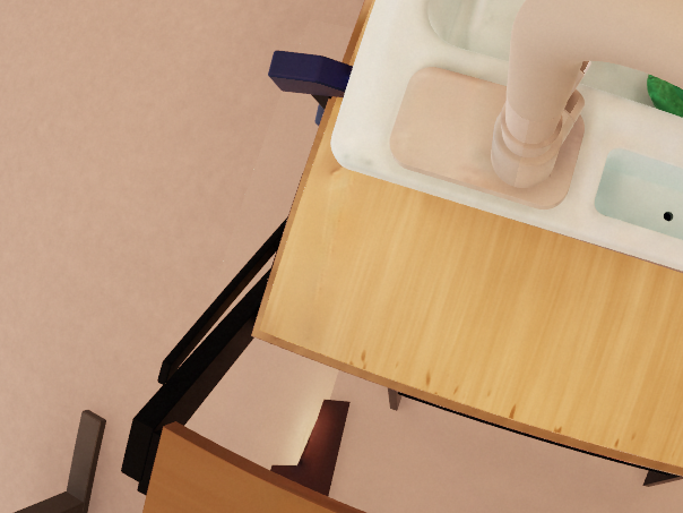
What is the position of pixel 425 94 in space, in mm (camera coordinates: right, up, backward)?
(39, 76, -269)

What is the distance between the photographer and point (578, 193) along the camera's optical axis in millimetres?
257

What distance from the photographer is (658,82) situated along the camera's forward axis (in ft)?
0.926

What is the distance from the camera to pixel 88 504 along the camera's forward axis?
1.258 m

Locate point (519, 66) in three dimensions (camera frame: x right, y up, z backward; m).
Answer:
(0.043, 0.046, -0.135)

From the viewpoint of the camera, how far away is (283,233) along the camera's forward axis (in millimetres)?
392

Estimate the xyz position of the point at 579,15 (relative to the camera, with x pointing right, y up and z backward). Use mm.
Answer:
(45, 45, -99)

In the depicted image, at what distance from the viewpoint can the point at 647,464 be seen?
1.069 ft

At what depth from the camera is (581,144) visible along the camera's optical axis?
10.16 inches

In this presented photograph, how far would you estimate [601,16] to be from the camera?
9.5cm

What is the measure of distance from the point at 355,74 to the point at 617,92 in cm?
15.5

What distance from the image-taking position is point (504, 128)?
0.200 meters

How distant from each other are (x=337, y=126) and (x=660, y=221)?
0.580 feet

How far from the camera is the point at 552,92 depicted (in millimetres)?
142
